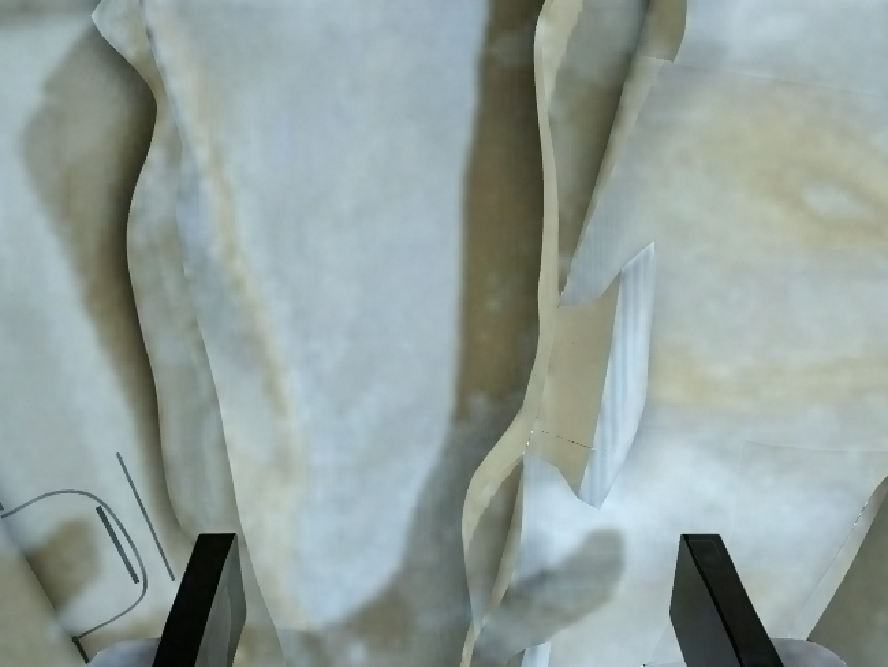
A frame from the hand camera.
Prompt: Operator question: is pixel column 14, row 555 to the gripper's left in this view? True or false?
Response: true

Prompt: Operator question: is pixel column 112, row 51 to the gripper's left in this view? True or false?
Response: true

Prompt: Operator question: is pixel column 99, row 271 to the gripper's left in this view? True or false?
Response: true

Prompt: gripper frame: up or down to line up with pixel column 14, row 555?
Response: down

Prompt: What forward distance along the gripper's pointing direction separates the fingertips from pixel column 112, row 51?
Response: 6.7 centimetres

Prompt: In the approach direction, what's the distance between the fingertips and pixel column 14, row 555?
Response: 4.5 centimetres

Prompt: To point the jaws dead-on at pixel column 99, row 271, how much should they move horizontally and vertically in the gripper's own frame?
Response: 9.0 centimetres to the left / 3.7 centimetres up

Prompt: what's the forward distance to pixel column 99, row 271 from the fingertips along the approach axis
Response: 6.2 centimetres

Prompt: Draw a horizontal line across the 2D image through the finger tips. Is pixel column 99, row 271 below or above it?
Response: above

